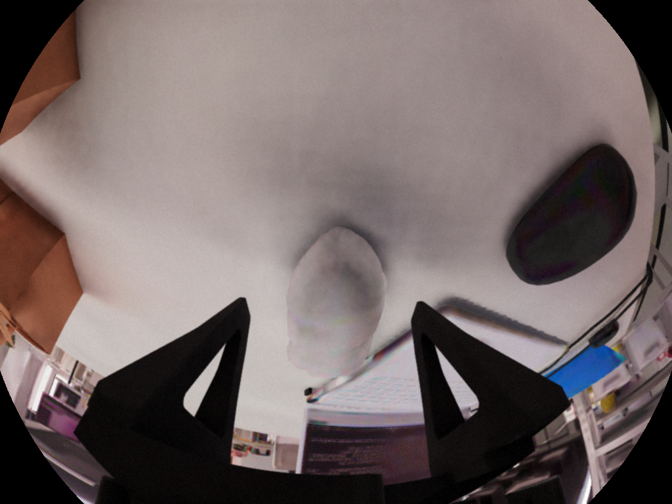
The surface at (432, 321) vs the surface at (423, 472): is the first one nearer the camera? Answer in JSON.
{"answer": true}
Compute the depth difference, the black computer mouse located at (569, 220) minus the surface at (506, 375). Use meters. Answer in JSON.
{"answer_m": 0.030}
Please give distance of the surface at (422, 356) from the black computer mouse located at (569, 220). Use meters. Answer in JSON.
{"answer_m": 0.097}
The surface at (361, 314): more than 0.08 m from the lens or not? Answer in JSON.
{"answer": true}
